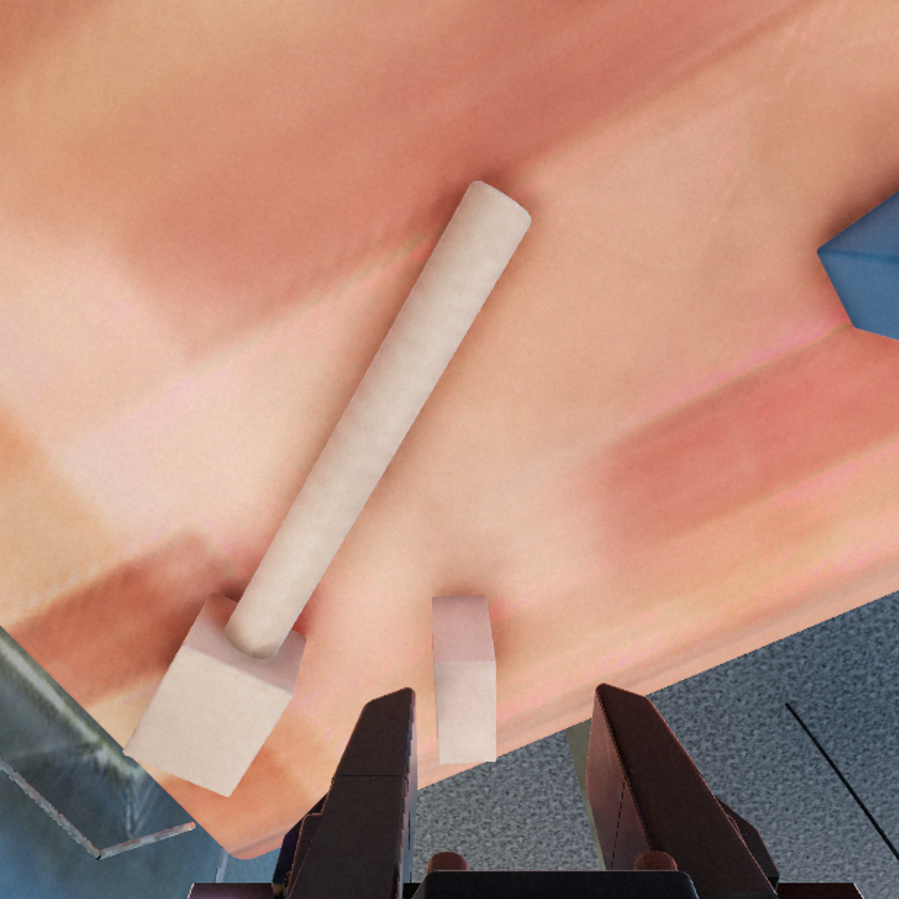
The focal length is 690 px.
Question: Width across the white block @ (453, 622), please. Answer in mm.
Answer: About 14mm, judging by the image.

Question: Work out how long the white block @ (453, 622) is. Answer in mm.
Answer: 39mm end to end.

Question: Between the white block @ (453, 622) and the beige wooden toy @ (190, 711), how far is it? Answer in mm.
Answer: It comes to 62mm.

